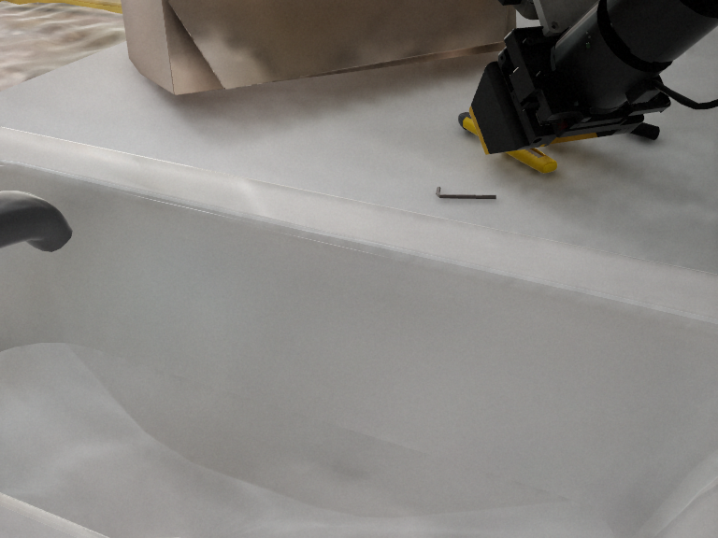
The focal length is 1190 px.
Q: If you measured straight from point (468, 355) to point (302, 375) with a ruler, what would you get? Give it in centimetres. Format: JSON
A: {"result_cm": 10.7}
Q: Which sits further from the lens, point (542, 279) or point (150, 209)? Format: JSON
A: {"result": "point (150, 209)"}
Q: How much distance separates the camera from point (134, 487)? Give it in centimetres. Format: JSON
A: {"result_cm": 66.5}
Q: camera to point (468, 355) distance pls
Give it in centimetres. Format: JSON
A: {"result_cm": 62.1}
